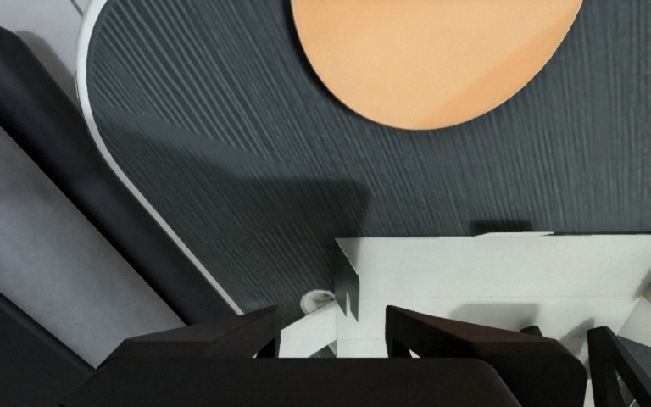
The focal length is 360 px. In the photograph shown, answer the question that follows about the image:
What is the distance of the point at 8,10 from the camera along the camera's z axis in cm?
34.5

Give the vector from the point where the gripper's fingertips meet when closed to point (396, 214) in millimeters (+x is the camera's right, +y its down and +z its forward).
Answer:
(30, -41, 23)

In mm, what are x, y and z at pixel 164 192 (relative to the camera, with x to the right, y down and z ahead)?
(-71, -5, 159)

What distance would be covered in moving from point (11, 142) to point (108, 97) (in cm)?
20.5

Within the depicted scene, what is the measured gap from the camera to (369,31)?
0.114 meters

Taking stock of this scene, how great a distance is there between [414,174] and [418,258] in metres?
0.045

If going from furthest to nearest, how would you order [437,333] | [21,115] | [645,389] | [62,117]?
[62,117] → [21,115] → [645,389] → [437,333]

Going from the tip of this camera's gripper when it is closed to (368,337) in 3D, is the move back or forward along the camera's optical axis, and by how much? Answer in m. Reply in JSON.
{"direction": "forward", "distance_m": 0.064}

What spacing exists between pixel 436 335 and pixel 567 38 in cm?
11.5

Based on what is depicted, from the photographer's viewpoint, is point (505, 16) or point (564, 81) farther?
point (564, 81)

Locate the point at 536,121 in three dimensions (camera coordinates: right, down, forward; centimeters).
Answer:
(8.4, -3.2, 14.2)

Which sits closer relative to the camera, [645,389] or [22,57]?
[645,389]

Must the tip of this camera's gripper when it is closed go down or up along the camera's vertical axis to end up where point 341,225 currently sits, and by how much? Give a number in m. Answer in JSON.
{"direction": "up", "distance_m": 0.036}

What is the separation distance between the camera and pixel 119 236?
34.2 centimetres

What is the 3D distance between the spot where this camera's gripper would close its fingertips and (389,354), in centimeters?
2.5

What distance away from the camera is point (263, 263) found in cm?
18.0

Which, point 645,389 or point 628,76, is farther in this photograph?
point 645,389

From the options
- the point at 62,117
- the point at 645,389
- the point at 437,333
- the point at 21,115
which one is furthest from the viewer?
the point at 62,117

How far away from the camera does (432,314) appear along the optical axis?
195 mm

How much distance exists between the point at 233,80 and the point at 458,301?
154 millimetres

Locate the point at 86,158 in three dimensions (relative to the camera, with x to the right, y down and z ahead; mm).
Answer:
(-213, -41, 320)

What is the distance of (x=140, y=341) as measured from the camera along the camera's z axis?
0.067m

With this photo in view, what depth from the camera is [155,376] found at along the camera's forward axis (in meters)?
0.059

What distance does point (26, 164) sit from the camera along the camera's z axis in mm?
274

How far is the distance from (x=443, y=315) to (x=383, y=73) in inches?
5.38

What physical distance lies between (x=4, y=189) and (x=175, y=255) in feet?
0.532

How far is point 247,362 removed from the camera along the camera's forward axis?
0.200 ft
